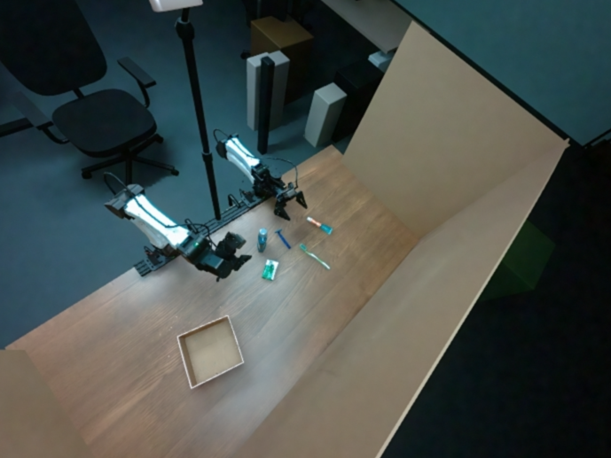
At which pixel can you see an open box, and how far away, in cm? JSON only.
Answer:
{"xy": [203, 347], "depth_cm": 103.2}

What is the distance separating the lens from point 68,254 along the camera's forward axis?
1767 mm

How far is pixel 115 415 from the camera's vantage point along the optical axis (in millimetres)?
899

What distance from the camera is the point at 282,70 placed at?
207.0 centimetres

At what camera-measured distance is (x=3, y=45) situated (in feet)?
4.451

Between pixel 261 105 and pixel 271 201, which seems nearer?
pixel 271 201

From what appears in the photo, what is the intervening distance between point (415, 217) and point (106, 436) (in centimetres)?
157.3

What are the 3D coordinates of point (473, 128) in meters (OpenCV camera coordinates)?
(0.653, -0.388, 0.982)

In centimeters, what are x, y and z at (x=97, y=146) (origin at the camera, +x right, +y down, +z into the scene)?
(-124.8, -49.6, 161.5)

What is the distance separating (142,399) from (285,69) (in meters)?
2.254

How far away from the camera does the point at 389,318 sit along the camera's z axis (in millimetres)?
775

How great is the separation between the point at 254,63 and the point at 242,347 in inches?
77.36

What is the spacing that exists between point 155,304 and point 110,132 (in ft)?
4.107

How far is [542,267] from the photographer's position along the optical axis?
66.12 inches

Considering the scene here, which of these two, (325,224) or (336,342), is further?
(325,224)

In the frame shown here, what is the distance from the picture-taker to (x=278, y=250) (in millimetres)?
1272

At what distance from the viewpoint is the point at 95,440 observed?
0.864m

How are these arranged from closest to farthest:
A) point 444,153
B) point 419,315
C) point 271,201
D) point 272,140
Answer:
point 419,315 < point 444,153 < point 271,201 < point 272,140
